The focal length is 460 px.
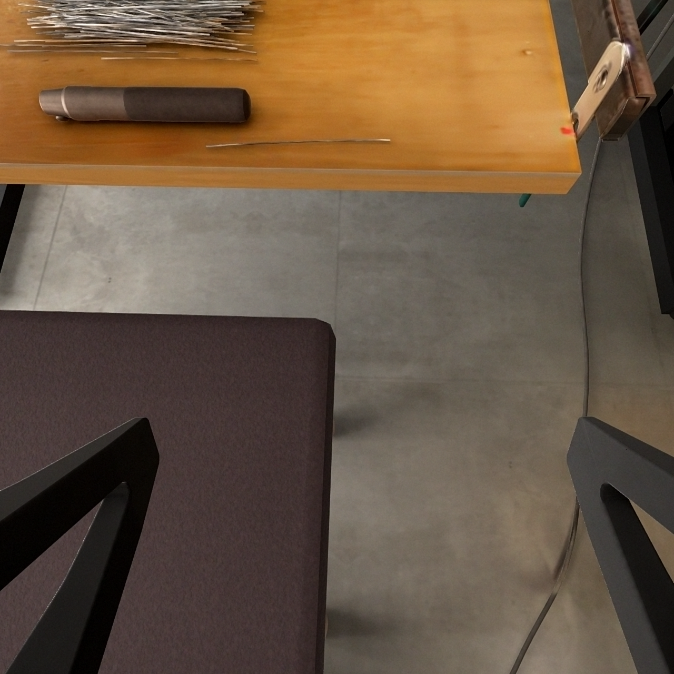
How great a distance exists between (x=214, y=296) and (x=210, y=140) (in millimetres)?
747

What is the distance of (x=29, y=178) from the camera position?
21.4 centimetres

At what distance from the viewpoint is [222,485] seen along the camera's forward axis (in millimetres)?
339

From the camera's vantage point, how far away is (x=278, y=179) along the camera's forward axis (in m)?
0.208

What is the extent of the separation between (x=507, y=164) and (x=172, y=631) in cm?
34.5

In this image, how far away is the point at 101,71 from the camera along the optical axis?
0.720ft

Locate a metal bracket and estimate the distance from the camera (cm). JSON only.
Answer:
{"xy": [610, 69], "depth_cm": 17.6}

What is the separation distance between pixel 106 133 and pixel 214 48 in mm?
66

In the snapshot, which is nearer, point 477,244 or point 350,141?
point 350,141

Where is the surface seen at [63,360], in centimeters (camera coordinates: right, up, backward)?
(-21.8, -1.9, -37.0)

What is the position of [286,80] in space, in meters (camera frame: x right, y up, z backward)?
(-0.023, 0.119, -0.216)

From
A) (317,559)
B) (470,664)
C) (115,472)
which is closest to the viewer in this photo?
(115,472)

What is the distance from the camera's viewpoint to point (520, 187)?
20.7cm

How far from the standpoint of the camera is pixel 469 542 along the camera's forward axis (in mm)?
781

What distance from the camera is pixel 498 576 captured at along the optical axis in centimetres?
76.4

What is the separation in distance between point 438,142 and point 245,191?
0.866m

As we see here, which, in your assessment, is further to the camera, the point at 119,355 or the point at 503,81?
the point at 119,355

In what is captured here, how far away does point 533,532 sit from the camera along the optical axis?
2.570 ft
